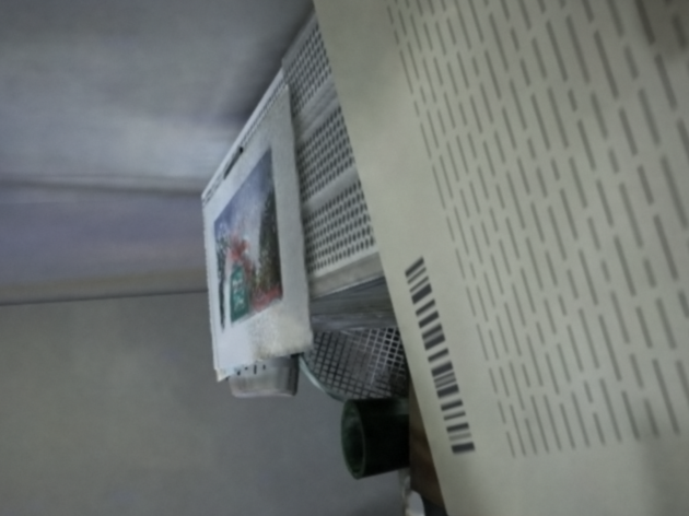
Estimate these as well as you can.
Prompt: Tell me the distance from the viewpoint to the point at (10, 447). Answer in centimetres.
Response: 164.9 centimetres.

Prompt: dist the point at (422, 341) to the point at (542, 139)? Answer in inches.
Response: 3.0 inches.

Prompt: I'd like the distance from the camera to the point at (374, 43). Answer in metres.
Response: 0.189 metres.

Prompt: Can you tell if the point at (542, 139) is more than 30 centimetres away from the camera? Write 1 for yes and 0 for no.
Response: 0

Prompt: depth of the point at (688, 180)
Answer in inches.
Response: 3.9 inches.

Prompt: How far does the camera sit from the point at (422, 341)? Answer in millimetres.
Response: 194 millimetres.

